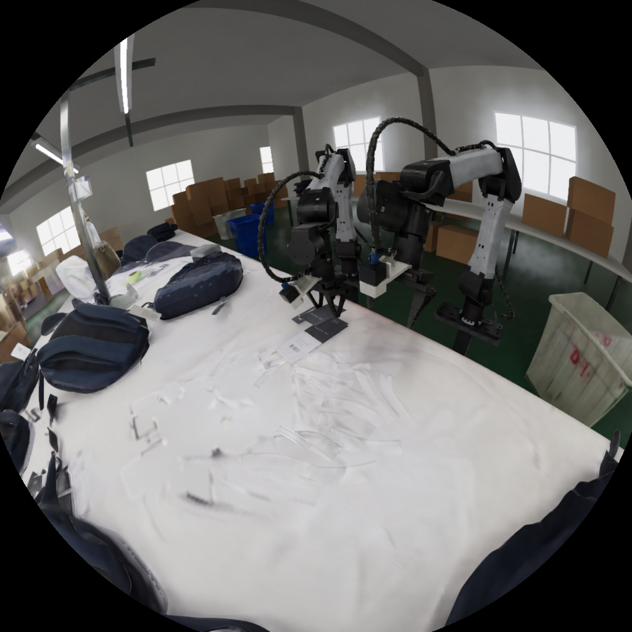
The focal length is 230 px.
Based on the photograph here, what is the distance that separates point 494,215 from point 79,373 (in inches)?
46.26

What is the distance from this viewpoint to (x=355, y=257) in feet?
2.571

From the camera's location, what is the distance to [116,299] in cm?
88.8

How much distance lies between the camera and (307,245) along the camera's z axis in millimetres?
416

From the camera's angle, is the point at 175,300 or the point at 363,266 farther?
the point at 175,300

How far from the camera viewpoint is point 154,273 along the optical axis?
1320 millimetres

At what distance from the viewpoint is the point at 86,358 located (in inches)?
18.21

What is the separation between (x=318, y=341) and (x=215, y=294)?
17.88 inches

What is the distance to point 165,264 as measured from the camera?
1.453 metres

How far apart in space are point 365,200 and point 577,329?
127.6cm

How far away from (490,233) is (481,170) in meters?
0.152

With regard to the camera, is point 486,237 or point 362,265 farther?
point 486,237

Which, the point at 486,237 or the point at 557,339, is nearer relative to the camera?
the point at 486,237

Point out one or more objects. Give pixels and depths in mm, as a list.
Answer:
- navy backpack (179,293): 726 mm
- navy bag (86,358): 461 mm

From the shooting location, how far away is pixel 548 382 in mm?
821

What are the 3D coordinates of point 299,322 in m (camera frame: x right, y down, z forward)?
(-0.048, 0.018, 0.654)

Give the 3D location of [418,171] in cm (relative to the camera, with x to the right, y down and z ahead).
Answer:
(16.0, -22.6, 28.9)

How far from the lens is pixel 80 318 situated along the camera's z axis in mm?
537
